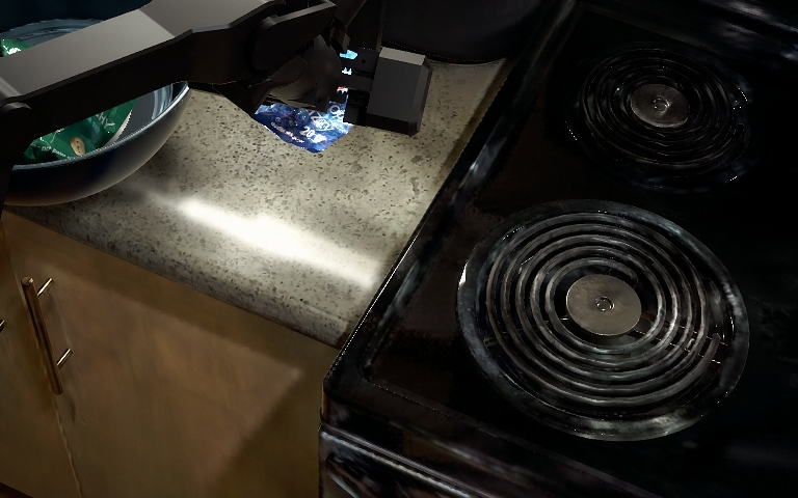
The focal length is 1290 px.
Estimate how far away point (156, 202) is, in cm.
115.1
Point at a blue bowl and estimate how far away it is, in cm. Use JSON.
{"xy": [113, 170], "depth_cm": 105.6}
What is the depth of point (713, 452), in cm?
96.2
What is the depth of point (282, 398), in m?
1.276
